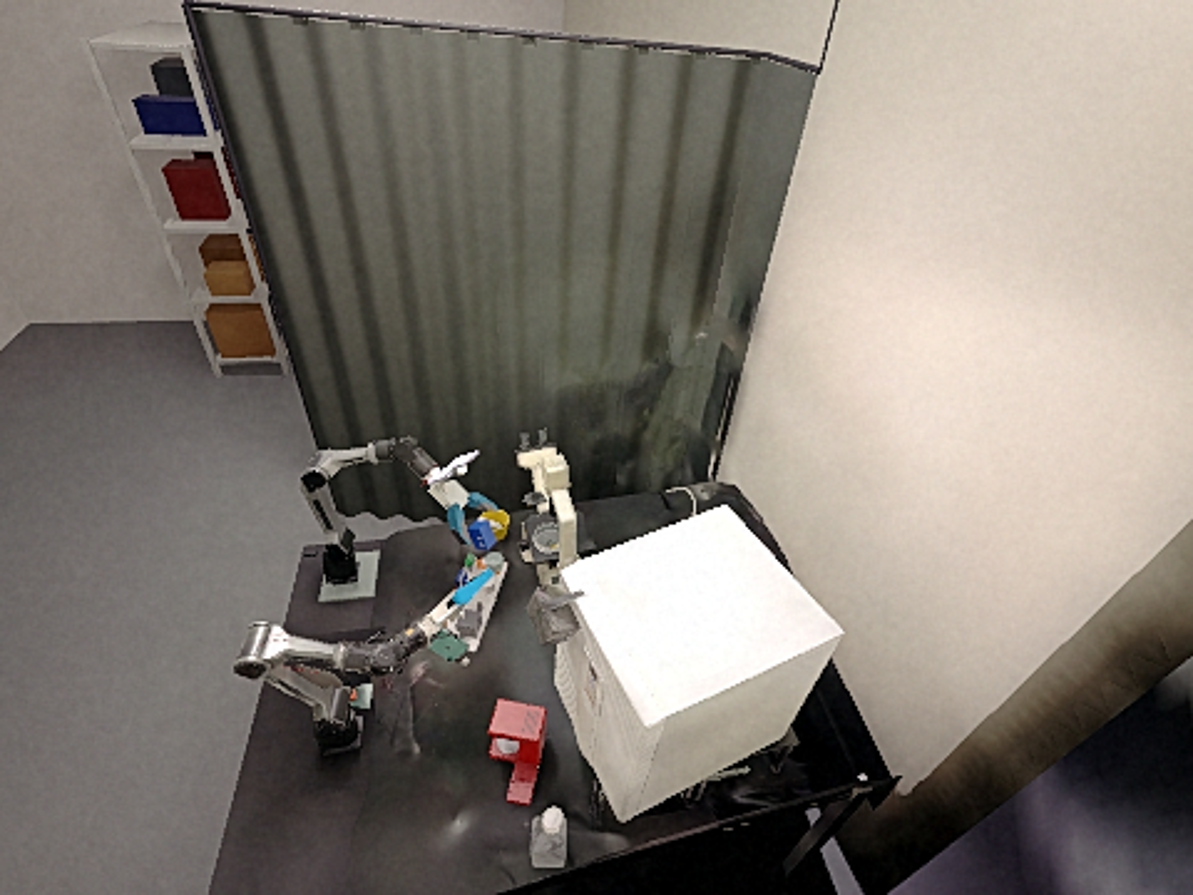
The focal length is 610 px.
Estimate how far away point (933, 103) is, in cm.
130.5
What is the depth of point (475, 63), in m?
1.812
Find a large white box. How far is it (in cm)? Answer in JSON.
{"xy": [637, 682], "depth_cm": 102.6}
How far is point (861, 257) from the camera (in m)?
1.575
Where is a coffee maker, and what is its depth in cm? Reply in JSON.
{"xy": [508, 727], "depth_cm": 144.8}
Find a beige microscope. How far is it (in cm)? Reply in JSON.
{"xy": [572, 535], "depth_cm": 168.1}
